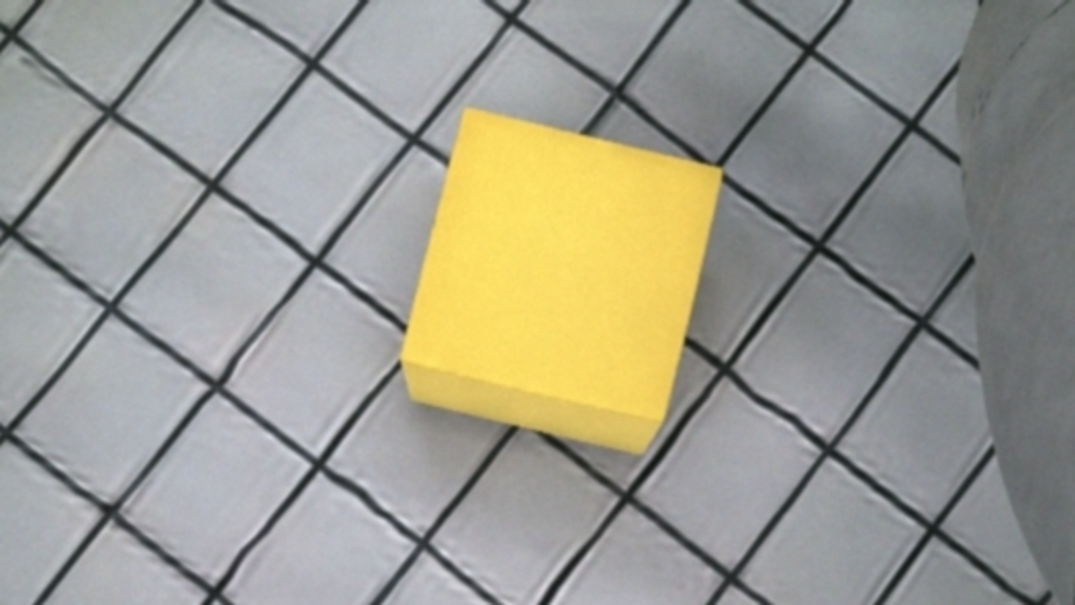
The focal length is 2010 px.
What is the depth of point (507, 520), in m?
0.581
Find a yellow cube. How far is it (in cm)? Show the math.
Position in the image: (577, 305)
Opposite edges: (427, 250), (690, 314)
Apparent span = √((690 − 427)² + (314 − 250)²) = 271 px
Real span ≈ 7.1 cm
Distance from the camera = focal length × real span / apparent span = 2010 × 7.1 / 271 = 52.7 cm
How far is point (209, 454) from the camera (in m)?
0.582
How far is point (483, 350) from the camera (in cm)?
52.0
